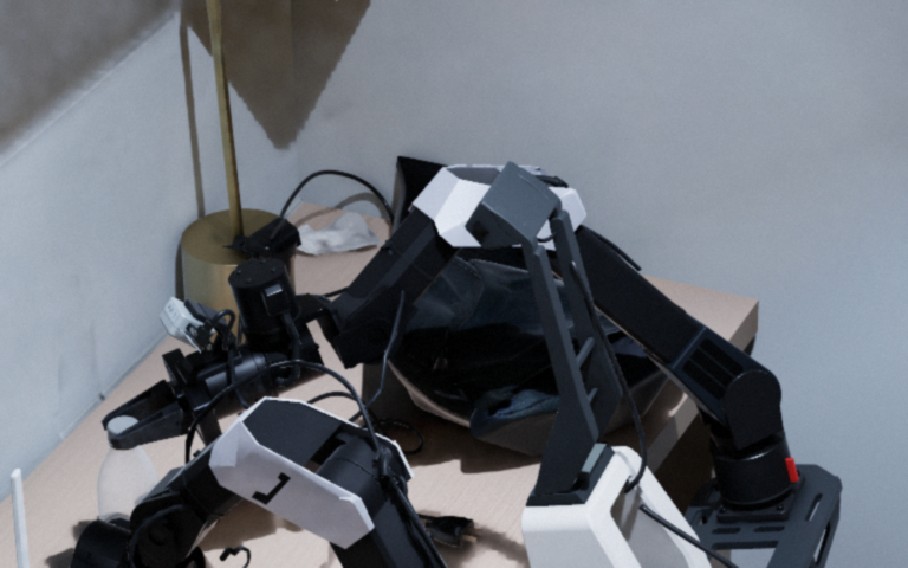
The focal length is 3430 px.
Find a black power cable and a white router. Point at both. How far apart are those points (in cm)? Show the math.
Black power cable: at (456, 534), depth ≈ 331.3 cm
White router: at (18, 497), depth ≈ 313.5 cm
Gap in the image plane ≈ 40.4 cm
Depth gap = 331.3 − 313.5 = 17.8 cm
Straight-line distance = √(gap in the image plane² + depth gap²) = √(40.4² + 17.8²) = 44.1 cm
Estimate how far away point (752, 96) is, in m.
3.60
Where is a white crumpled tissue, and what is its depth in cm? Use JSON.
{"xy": [351, 234], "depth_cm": 382.9}
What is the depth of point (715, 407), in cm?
335.5
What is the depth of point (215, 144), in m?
3.70
